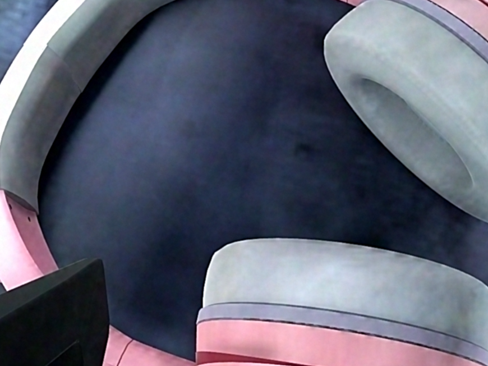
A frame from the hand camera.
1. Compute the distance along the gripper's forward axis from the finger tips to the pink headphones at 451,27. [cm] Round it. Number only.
12
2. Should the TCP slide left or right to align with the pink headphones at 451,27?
right
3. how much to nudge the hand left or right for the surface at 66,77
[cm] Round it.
left 10
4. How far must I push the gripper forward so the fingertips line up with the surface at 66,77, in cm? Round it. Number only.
17
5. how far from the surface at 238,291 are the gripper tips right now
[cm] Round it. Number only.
10
